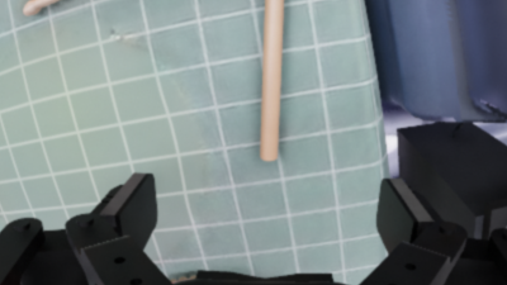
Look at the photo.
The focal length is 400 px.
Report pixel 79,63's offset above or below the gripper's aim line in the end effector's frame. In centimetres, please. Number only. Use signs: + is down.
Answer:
-3.2
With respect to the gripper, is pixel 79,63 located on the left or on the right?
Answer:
left
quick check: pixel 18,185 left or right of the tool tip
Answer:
left
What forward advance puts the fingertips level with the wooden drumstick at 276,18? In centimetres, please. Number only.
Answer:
18.6
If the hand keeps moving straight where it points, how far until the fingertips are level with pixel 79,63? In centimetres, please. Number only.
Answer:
20.7
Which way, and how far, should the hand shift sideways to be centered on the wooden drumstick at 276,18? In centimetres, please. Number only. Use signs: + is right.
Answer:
0.6
